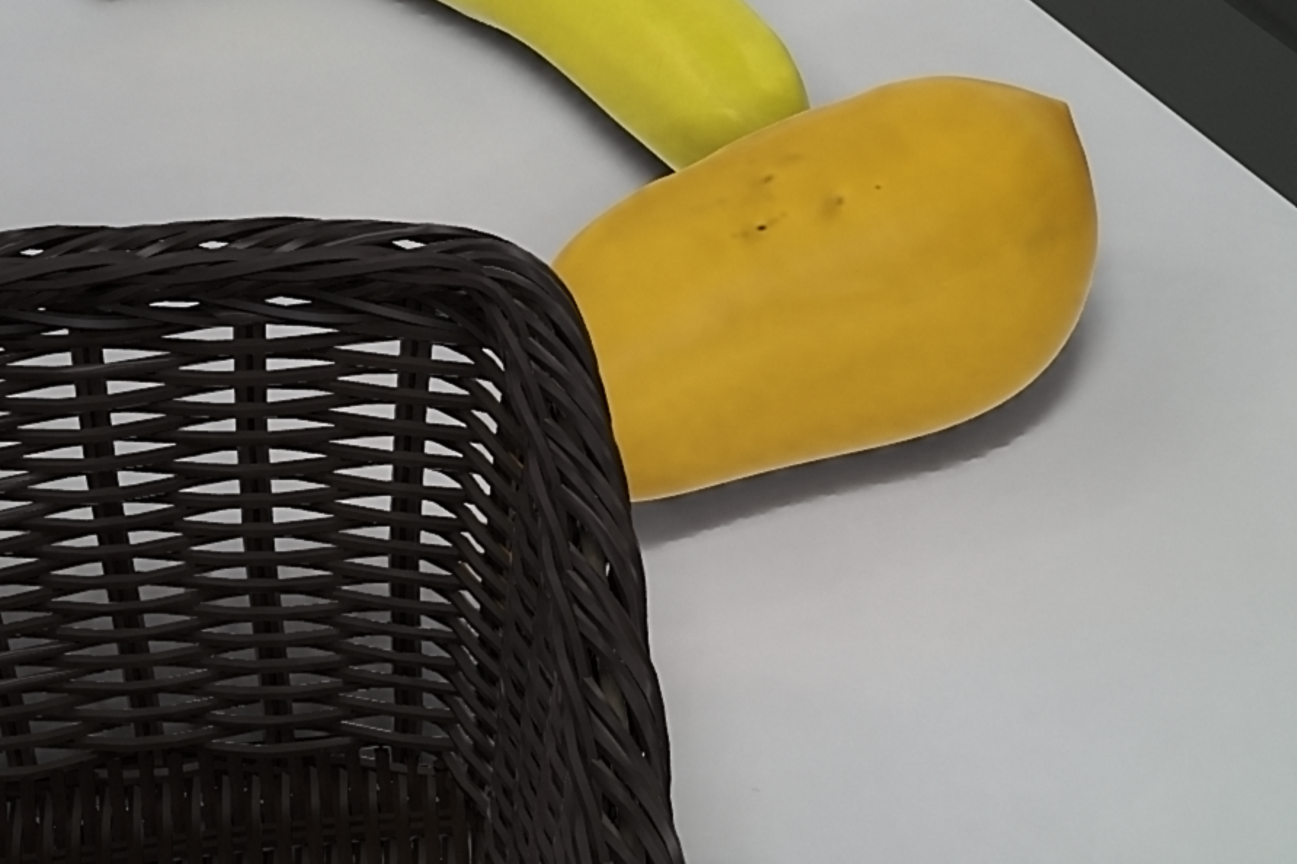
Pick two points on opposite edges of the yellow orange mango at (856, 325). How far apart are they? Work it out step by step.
Actual span ≈ 6.2 cm
Edge pixels: (786, 119), (897, 442)
Span in the image = √((897 − 786)² + (442 − 119)²) = 342 px
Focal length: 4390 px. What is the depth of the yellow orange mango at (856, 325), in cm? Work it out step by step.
Depth = focal length × actual span ÷ span in the image = 4390 × 6.2 ÷ 342 = 79.6 cm
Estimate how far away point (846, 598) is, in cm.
76.8
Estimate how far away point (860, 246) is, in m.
0.769
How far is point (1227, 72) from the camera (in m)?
2.119
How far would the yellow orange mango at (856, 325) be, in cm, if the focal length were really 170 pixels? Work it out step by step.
Depth = focal length × actual span ÷ span in the image = 170 × 6.2 ÷ 342 = 3.1 cm
